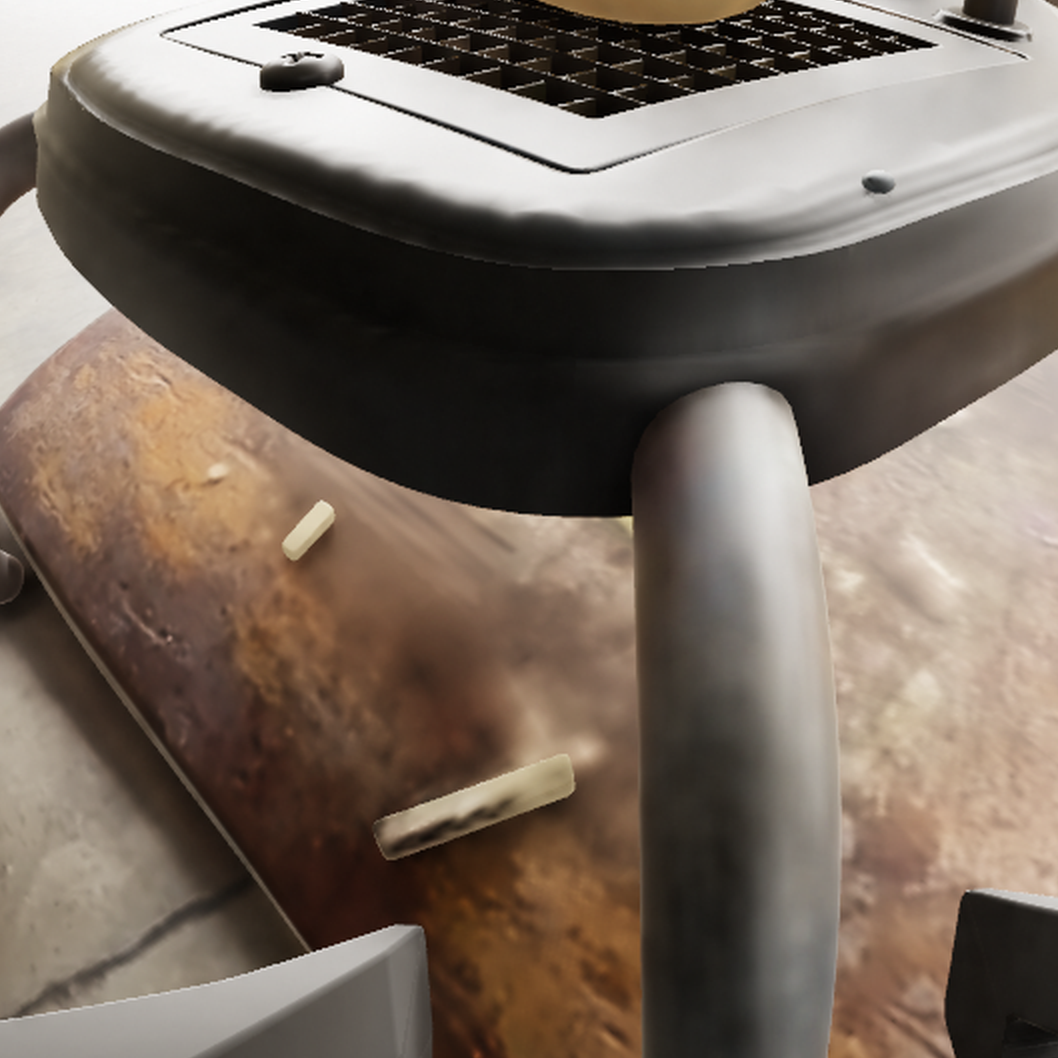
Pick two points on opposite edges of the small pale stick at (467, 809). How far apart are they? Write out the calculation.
Actual size ≈ 4.3 cm
Endpoints: (378, 842), (573, 772)
Size in the image = √((573 − 378)² + (842 − 772)²) = 207 px
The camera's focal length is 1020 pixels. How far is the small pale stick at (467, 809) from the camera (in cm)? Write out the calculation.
Depth = focal length × actual size ÷ size in the image = 1020 × 4.3 ÷ 207 = 21.2 cm
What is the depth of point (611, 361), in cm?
9.7
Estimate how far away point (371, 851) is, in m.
0.205
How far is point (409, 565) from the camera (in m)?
0.241
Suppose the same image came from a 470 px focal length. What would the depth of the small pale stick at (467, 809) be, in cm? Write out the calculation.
Depth = focal length × actual size ÷ size in the image = 470 × 4.3 ÷ 207 = 9.8 cm
